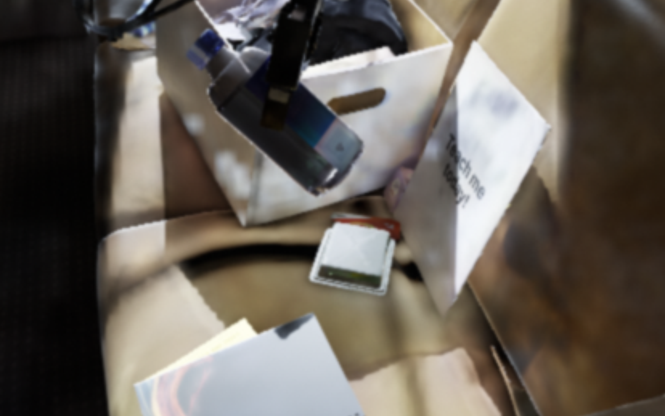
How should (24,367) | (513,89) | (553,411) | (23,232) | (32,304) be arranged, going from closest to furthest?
(553,411), (513,89), (24,367), (32,304), (23,232)

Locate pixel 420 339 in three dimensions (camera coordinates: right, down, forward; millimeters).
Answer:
(113, 170, 950)

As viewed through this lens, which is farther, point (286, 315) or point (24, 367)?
point (24, 367)

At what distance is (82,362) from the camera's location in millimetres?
1485

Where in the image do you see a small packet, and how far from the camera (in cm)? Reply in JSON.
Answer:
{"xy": [370, 252], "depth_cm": 102.6}

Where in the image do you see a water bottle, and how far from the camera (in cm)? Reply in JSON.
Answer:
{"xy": [301, 156], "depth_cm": 66.0}

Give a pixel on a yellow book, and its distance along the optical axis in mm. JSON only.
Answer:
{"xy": [241, 334], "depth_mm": 885}

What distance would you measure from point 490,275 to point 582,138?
0.227m

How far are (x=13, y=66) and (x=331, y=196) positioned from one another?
1499 mm

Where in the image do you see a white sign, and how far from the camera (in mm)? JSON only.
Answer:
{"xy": [465, 150], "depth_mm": 1000}

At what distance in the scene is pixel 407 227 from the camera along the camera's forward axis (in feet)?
3.673

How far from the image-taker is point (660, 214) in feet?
2.366

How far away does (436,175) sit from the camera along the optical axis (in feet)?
3.490

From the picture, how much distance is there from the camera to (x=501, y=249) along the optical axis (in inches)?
36.46

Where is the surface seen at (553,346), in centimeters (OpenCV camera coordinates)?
(25.3, 15.8, 83.7)

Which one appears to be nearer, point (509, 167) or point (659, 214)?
point (659, 214)

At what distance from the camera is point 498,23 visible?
3.243ft

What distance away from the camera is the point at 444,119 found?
106.1 cm

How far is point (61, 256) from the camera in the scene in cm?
168.9

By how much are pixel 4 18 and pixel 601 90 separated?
6.587 ft

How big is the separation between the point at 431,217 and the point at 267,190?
23.9 centimetres
